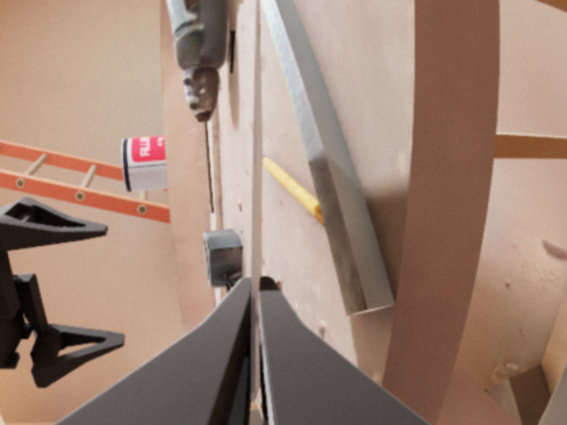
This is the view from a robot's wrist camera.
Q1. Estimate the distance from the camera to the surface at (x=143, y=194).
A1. 1543 mm

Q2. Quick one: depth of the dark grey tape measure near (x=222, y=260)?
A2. 474 mm

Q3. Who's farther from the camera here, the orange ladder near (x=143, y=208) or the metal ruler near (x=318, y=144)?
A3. the orange ladder

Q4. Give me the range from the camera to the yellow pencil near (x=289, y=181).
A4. 249 mm

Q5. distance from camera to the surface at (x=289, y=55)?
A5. 204 mm

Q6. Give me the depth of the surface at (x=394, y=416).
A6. 41 mm

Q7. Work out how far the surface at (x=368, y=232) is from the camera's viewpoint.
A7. 159 mm

